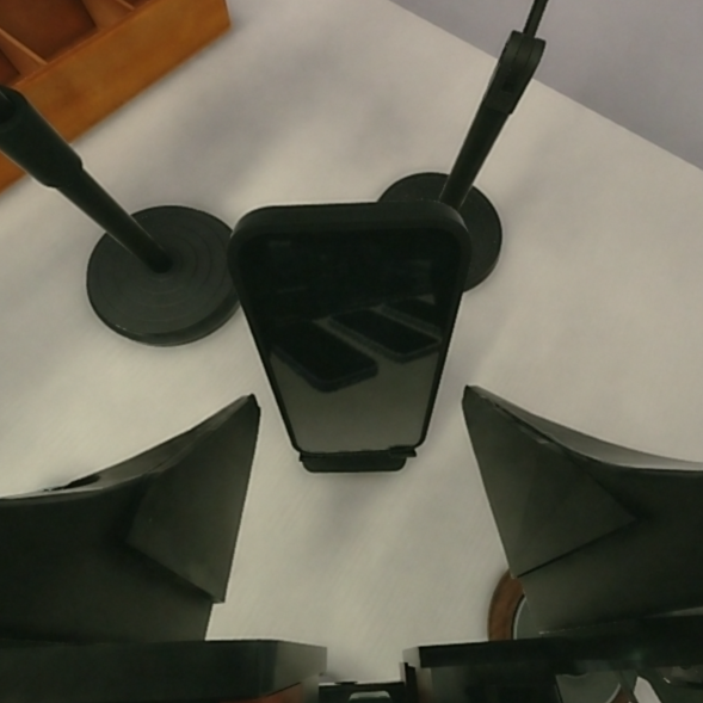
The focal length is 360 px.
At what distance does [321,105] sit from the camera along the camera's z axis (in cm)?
34.1

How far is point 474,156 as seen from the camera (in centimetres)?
21.2

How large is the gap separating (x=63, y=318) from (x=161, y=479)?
259 millimetres

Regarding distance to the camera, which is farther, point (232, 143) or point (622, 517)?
point (232, 143)

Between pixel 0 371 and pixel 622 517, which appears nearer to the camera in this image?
pixel 622 517

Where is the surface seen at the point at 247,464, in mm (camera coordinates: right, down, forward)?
(-38, 42, 135)

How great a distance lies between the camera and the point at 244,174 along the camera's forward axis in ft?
1.028

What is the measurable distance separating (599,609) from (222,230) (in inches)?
11.35

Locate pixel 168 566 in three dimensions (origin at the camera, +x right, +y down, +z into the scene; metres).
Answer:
(-0.040, 0.047, 0.082)

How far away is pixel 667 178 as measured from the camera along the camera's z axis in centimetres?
34.0

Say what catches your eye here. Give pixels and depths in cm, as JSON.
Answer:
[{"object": "black phone stand", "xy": [479, 216], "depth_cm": 29.1}]

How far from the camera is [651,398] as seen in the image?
27.5cm

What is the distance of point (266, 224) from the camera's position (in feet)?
0.328

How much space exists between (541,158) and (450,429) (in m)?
0.278

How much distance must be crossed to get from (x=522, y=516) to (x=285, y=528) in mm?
177

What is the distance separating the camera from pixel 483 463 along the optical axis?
12.9 centimetres

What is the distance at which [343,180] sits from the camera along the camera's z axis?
0.317 meters

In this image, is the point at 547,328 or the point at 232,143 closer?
the point at 547,328
